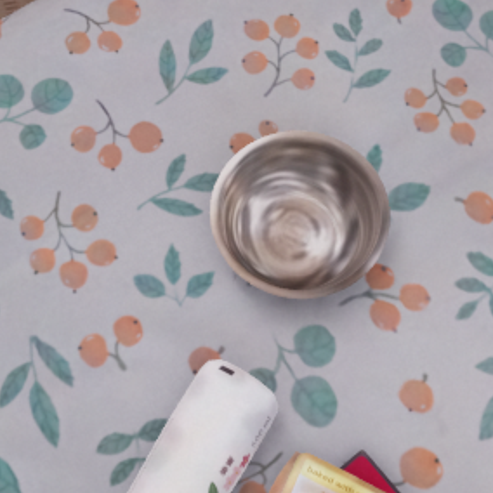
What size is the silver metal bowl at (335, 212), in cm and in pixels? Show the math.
True size ≈ 13.0 cm
Edge pixels: (210, 214), (390, 214)
Size in pixels = 390 - 210 = 180 px
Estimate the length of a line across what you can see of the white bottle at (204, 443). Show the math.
True size ≈ 6.0 cm
Edge pixels: (167, 422), (246, 467)
Size in pixels = sqrt((246 - 167)^2 + (467 - 422)^2) = 91 px
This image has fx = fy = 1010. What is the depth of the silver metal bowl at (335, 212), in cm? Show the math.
Distance = focal length * true size / size in pixels = 1010 * 13.0 / 180 = 72.9 cm
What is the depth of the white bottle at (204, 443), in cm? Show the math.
Distance = focal length * true size / size in pixels = 1010 * 6.0 / 91 = 66.6 cm
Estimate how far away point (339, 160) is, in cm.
77.0
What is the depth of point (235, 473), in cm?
66.7
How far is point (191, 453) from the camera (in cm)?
65.9
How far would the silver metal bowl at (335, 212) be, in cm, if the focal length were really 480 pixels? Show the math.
Distance = focal length * true size / size in pixels = 480 * 13.0 / 180 = 34.7 cm
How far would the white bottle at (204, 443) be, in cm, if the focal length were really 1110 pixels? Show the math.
Distance = focal length * true size / size in pixels = 1110 * 6.0 / 91 = 73.2 cm
